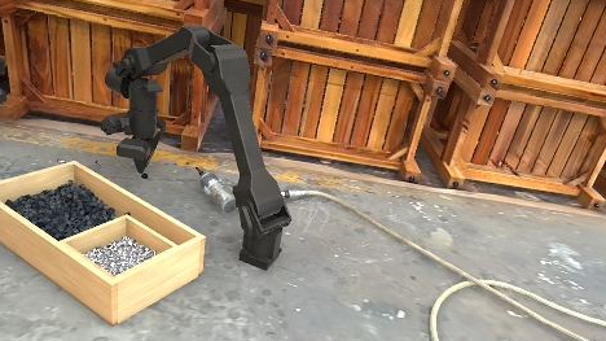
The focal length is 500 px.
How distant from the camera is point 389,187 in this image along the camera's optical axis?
1.411 m

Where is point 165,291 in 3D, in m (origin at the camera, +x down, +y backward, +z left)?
(0.210, -0.854, 0.235)

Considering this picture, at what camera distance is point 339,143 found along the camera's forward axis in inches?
59.50

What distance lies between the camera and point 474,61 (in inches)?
55.94

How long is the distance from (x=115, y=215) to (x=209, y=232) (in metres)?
0.184

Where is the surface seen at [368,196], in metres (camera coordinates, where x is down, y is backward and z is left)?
(0.076, -1.338, -0.176)

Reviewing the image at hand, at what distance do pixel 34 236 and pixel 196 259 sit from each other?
0.847 ft

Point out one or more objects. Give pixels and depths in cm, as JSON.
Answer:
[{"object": "light wooden parts box", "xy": [26, 245], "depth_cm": 85.9}]

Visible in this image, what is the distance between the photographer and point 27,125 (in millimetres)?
1362

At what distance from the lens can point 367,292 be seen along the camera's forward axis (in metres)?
0.964

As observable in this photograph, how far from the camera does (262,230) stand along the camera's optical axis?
91.8cm

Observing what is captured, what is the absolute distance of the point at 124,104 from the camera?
1451 mm

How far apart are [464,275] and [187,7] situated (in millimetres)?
926

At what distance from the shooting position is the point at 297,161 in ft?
4.603
